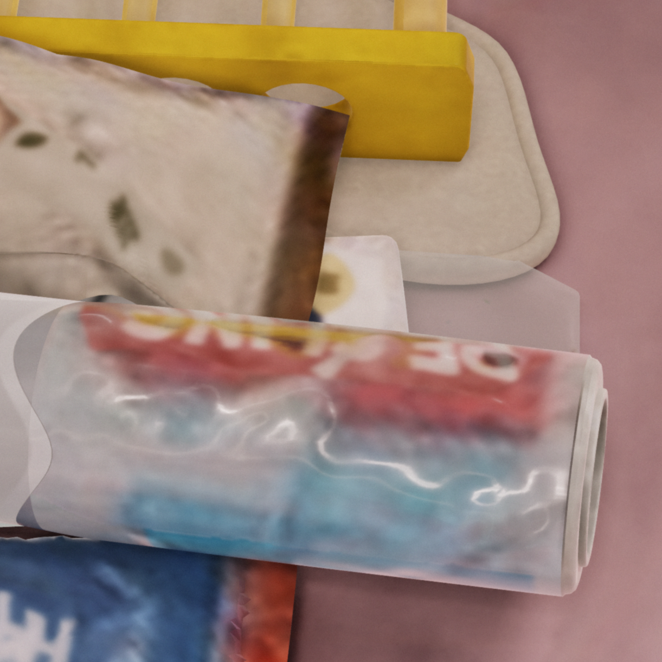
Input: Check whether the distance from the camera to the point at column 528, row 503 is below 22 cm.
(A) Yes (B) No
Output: (B) No
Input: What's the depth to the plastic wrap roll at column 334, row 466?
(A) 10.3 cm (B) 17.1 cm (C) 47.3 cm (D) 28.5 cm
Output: (C) 47.3 cm
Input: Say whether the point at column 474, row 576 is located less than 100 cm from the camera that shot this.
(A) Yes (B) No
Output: (A) Yes
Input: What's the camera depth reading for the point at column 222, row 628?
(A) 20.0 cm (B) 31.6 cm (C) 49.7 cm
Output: (C) 49.7 cm
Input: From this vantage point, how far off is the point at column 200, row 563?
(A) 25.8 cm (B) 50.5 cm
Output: (B) 50.5 cm
